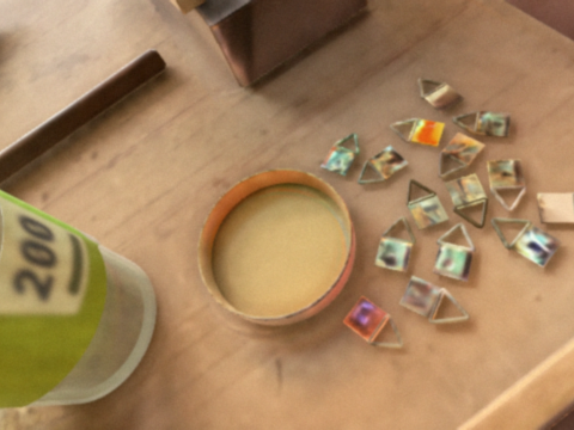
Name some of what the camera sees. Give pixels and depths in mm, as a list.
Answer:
- small square trinket (550,213): 162 mm
- round lid (264,271): 186 mm
- long dark brown rod (127,83): 257 mm

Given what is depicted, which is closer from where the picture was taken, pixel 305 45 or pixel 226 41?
pixel 226 41

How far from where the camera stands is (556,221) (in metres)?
0.160

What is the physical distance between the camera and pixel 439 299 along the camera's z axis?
15.9cm

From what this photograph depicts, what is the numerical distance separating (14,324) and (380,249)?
0.139 meters

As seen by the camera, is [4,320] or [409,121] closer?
[4,320]

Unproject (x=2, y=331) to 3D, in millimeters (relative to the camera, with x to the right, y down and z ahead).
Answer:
(-84, 35, 116)

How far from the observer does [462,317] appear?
0.505ft

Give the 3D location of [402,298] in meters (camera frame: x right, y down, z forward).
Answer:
(0.050, 0.036, 0.164)

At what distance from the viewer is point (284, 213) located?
197 mm

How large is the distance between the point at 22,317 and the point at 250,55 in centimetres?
17.6

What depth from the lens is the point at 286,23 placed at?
223 millimetres

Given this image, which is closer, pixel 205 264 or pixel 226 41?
pixel 205 264

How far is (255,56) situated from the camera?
22.9 cm

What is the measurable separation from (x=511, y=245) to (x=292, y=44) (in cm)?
16.9

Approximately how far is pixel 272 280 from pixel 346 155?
0.248ft

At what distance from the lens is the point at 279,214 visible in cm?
19.7

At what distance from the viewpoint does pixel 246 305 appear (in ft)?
0.594
